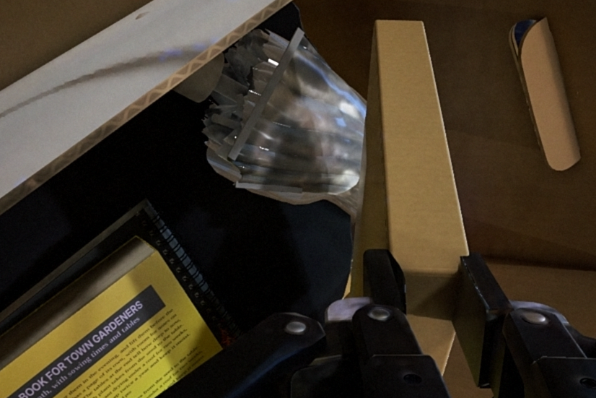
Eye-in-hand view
State whether the black spiral notebook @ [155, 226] appears left or right of the gripper. Reply in plain English.
Answer: Pretty sure it's left.
gripper pushed 120 millimeters where it points... still short of the black spiral notebook?
Answer: Yes.
